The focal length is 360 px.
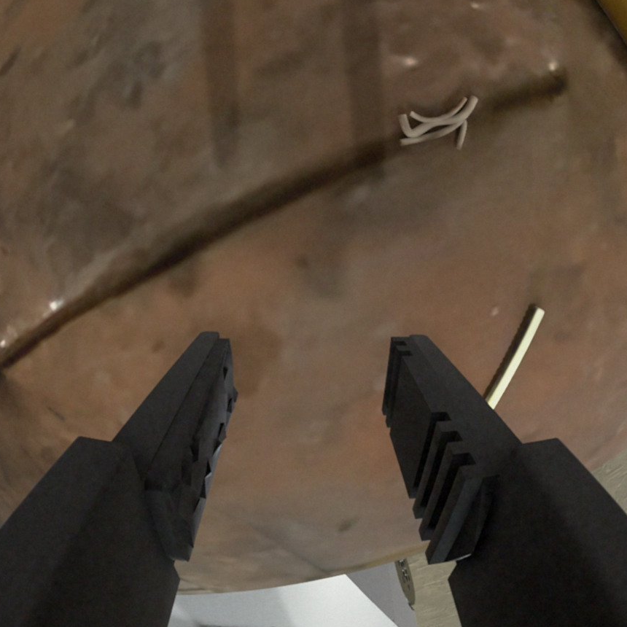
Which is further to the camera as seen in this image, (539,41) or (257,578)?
(257,578)

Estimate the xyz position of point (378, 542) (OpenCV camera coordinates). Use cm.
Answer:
(2.7, 9.4, 12.6)

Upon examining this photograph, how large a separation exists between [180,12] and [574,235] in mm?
132

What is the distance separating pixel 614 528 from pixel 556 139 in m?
0.103

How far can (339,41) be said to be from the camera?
0.244ft

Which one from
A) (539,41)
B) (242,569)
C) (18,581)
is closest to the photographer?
(18,581)

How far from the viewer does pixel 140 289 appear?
0.095 m

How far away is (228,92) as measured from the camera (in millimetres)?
79

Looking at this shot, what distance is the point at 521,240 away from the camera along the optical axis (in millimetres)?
89

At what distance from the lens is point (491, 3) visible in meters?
0.068

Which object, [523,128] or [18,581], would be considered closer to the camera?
[18,581]

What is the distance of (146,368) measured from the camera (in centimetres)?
10.3

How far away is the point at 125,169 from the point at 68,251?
0.107 feet

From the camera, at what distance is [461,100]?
0.076m

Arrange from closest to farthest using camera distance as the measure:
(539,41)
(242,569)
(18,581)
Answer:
(18,581) → (539,41) → (242,569)

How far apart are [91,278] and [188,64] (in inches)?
2.69

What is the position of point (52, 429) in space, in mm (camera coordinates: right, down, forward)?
(-105, 48, 114)

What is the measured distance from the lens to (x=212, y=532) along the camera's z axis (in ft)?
0.414

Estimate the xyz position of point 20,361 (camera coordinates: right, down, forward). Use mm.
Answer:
(-112, 19, 105)

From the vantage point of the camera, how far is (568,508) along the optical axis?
20 millimetres

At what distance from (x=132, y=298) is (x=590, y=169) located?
0.145m

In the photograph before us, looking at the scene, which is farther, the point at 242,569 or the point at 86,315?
the point at 242,569
